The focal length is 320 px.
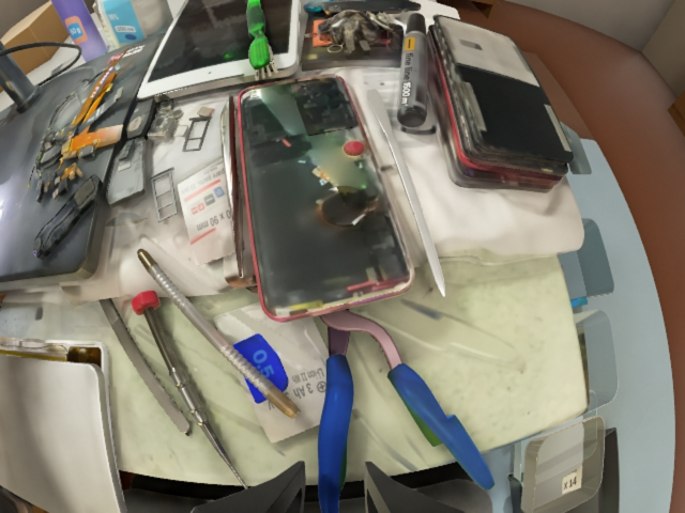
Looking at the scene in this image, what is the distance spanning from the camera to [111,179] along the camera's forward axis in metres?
0.17

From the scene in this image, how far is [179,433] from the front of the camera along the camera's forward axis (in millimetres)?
145

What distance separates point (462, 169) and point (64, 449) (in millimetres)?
315

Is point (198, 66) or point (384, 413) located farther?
point (198, 66)

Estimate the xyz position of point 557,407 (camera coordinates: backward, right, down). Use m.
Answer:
(-0.150, 0.135, 0.095)

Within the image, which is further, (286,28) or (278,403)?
(286,28)

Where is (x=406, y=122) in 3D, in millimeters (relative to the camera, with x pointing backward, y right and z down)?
(-184, 40, -85)

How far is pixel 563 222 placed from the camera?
0.579ft

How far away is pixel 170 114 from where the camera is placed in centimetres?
19.9

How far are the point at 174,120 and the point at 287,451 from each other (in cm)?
23.6

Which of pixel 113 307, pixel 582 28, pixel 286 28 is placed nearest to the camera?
pixel 113 307

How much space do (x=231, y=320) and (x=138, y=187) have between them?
0.10 m

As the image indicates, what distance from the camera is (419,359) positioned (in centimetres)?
16.3

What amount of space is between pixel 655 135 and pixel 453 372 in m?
1.38

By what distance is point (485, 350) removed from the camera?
16.5cm

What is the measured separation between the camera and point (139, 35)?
0.746 feet

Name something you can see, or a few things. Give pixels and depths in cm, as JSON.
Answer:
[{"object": "white rectangular casing", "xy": [40, 345], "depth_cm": 15.1}, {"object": "red framed phone", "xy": [337, 188], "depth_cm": 17.1}, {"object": "blue handled pliers", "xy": [448, 430], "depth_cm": 14.1}]

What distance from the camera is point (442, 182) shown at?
0.18m
